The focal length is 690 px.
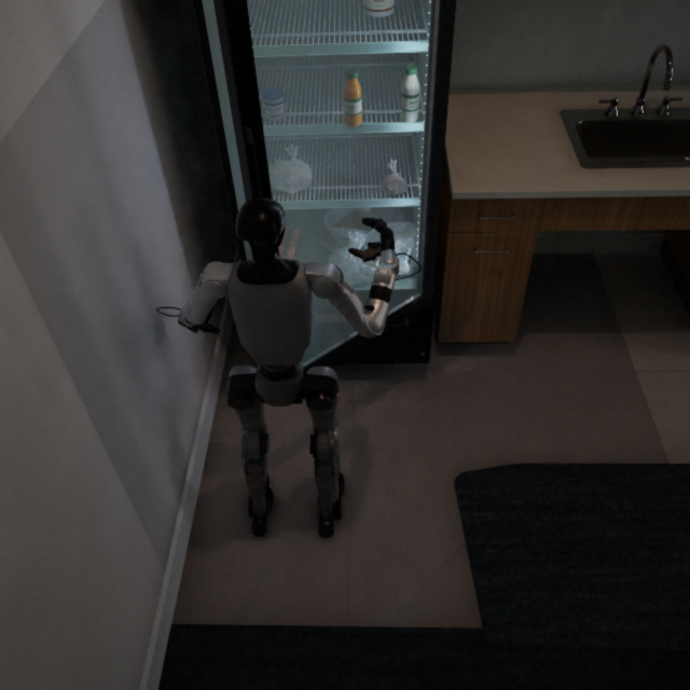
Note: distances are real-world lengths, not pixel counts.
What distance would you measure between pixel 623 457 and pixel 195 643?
1.684 meters

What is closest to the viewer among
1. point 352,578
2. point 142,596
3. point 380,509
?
point 142,596

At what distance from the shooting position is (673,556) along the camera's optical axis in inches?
91.70

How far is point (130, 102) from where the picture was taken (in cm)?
194.3

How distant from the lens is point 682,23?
269.0cm

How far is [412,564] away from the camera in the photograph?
2.347m

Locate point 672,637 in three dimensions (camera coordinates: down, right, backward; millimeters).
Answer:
(916, 1024, -2143)

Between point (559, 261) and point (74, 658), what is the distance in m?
2.776

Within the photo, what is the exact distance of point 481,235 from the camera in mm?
2532

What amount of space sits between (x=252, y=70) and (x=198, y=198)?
1.212m

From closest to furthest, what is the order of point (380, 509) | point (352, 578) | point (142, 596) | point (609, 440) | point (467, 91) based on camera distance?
point (142, 596) → point (352, 578) → point (380, 509) → point (609, 440) → point (467, 91)

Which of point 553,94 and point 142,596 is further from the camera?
point 553,94

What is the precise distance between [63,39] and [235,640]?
5.816 ft

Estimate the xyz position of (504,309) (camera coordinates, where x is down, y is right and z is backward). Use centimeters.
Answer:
(-14.3, 64.9, -279.6)

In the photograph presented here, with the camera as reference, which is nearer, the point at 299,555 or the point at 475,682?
the point at 475,682

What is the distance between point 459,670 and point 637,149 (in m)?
2.075

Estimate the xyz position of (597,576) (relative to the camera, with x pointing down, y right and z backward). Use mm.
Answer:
(773, 845, -2290)

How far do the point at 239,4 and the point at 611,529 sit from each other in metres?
2.034

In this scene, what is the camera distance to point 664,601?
7.298ft

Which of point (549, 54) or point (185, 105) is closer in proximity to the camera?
point (185, 105)

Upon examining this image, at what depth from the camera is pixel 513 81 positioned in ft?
9.435

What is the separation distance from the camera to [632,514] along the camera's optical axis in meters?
2.445

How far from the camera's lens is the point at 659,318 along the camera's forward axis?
10.302ft
